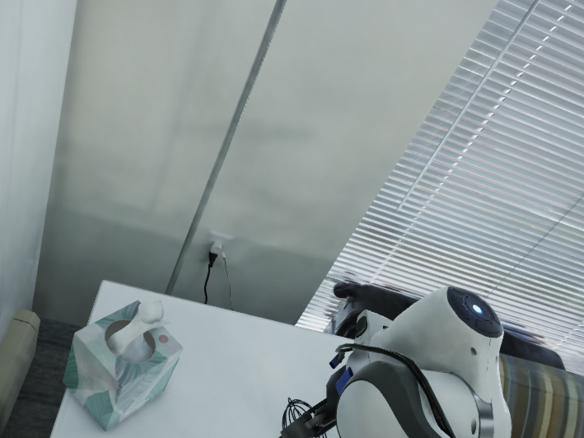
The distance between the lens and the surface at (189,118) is 129 centimetres.
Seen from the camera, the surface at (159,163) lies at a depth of 137 centimetres.
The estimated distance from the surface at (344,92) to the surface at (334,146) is 14 centimetres.
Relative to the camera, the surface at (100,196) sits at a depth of 143 centimetres.
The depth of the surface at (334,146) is 134 centimetres.
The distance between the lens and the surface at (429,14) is 115 centimetres.
